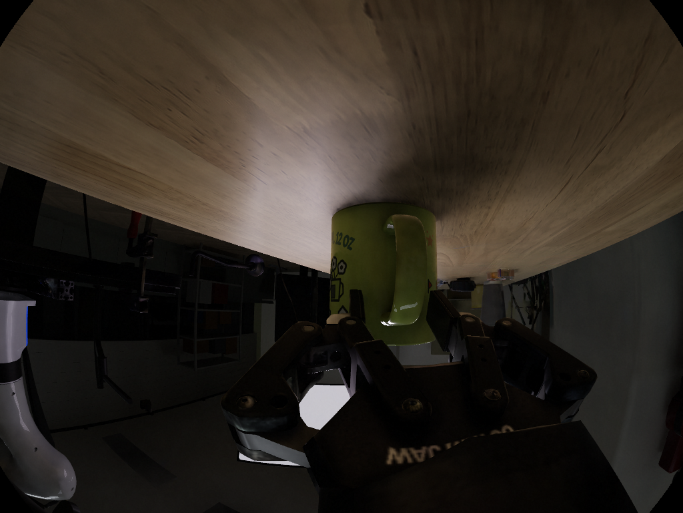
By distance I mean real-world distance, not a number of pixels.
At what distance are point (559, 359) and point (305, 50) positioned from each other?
14.4cm

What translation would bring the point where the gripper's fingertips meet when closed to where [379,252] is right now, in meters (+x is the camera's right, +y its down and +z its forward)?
(-0.008, -0.032, 0.010)

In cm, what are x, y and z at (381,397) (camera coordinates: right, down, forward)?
(1.2, 4.1, 7.3)

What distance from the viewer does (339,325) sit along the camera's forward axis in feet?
0.39

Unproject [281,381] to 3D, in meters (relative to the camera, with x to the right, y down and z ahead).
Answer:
(-0.020, 0.040, 0.082)

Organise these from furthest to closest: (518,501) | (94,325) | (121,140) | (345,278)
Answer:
(94,325), (345,278), (121,140), (518,501)

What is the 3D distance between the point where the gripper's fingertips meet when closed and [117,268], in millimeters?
427

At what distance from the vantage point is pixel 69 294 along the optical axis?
0.897 ft

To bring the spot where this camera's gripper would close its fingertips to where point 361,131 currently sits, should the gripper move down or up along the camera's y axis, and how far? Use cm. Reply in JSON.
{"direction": "up", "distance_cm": 8.2}

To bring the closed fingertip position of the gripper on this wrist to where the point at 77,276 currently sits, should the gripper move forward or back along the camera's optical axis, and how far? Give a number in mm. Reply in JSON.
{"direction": "forward", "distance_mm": 102}

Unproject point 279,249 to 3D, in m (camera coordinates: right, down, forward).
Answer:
(-0.085, -0.009, 0.368)

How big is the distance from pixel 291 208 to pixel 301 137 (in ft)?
0.32

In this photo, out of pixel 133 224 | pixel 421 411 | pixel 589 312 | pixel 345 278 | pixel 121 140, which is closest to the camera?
pixel 421 411

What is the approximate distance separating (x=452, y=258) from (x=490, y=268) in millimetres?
152

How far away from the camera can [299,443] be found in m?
0.07

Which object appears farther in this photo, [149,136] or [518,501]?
[149,136]

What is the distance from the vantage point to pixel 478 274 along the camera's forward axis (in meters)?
0.60

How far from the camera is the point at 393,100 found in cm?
8.7

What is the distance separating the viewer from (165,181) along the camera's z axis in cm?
15.0

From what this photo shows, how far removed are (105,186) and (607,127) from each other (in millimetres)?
298

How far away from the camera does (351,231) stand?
190 millimetres

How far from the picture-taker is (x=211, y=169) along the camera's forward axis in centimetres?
14.0

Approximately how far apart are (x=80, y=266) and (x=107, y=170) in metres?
0.29

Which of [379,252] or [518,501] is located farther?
[379,252]

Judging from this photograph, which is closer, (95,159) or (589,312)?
(95,159)

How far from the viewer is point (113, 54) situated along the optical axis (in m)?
0.05

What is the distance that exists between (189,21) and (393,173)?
0.398 feet
